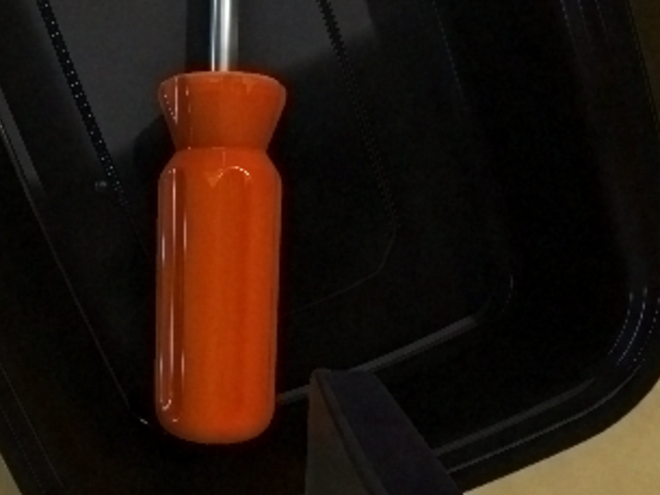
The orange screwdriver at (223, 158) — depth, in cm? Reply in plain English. Approximately 14.5 cm.
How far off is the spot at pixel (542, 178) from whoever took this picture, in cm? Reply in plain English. Roughly 16.4 cm.
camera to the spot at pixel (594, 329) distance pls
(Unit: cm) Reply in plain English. 15.9 cm from the camera.
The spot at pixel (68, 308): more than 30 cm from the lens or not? No.
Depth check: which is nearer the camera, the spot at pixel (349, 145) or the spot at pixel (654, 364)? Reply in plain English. Should be the spot at pixel (654, 364).
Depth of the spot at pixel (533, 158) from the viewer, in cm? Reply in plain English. Around 16.4 cm.
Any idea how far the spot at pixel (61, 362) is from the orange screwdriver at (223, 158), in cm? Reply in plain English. Best guess: 6.5 cm.
